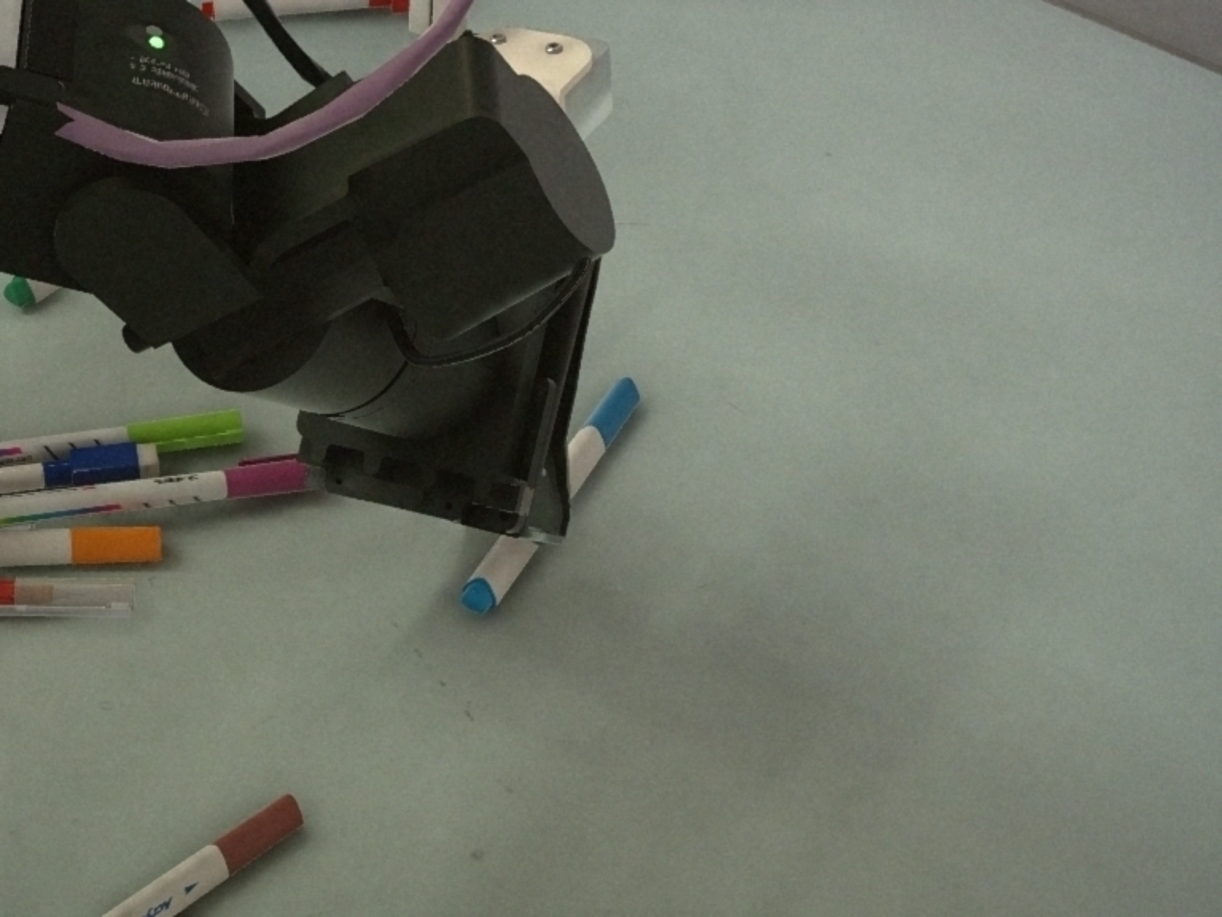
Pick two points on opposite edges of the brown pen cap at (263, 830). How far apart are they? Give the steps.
Physical size ~ 2.9 cm
Edge pixels: (224, 856), (299, 807)
Size in pixels = sqrt((299 - 224)**2 + (856 - 807)**2) = 90 px
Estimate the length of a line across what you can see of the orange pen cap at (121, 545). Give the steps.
Physical size ~ 3.0 cm
Edge pixels: (71, 545), (160, 545)
Size in pixels = 160 - 71 = 89 px
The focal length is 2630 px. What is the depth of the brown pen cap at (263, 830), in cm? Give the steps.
Distance = focal length * physical size / size in pixels = 2630 * 2.9 / 90 = 84.7 cm
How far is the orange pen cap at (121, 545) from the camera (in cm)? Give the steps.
Distance = focal length * physical size / size in pixels = 2630 * 3.0 / 89 = 88.7 cm
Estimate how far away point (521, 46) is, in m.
0.834
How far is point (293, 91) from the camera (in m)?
1.101
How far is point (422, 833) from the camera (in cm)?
83.7
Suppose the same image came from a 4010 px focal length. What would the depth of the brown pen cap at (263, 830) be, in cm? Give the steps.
Distance = focal length * physical size / size in pixels = 4010 * 2.9 / 90 = 129.2 cm
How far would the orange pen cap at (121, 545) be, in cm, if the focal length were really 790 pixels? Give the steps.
Distance = focal length * physical size / size in pixels = 790 * 3.0 / 89 = 26.6 cm
